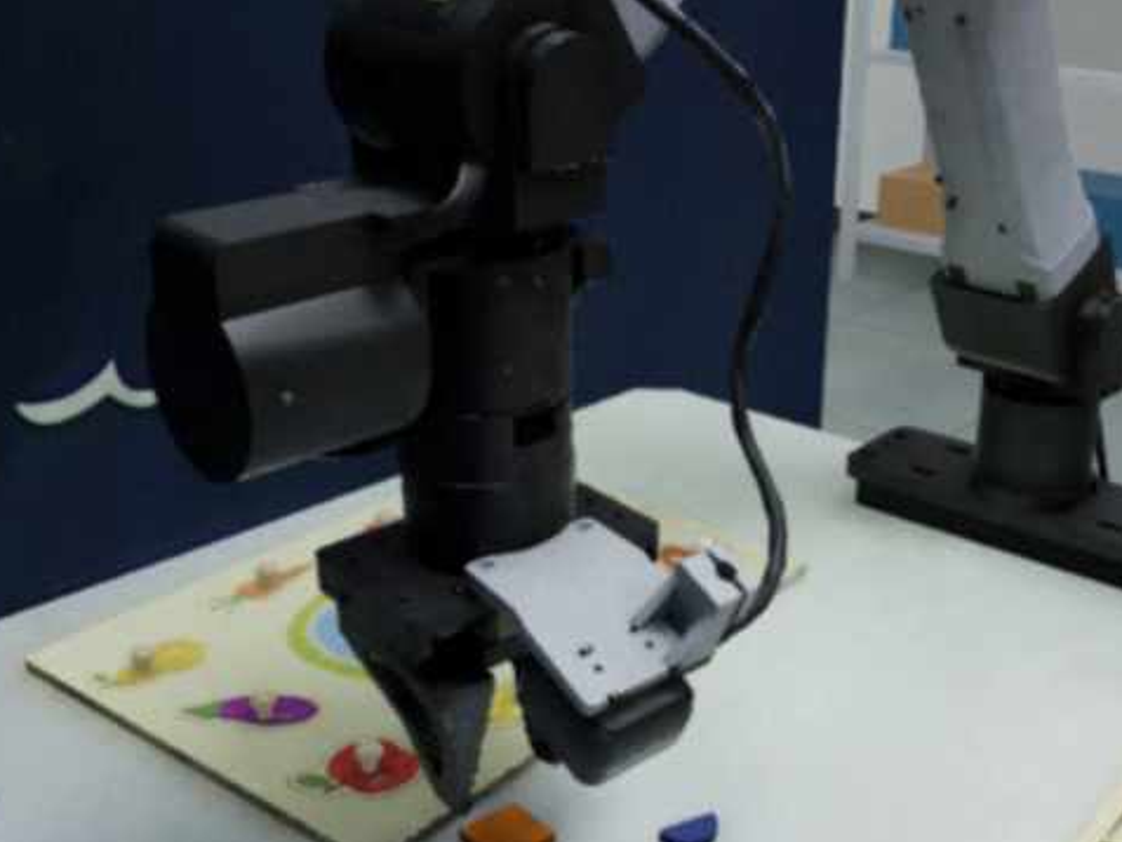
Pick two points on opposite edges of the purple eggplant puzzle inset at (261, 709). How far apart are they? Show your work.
Actual span ≈ 6.2 cm
Edge pixels: (174, 709), (324, 709)
Span in the image = 324 − 174 = 150 px
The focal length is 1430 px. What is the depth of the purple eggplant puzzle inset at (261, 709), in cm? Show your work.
Distance from the camera = focal length × actual span / span in the image = 1430 × 6.2 / 150 = 59.1 cm
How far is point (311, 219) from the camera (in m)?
0.388
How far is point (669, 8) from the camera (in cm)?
39.5
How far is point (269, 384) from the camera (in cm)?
37.4
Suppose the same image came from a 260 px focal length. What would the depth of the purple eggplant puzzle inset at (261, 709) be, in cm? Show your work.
Distance from the camera = focal length × actual span / span in the image = 260 × 6.2 / 150 = 10.7 cm
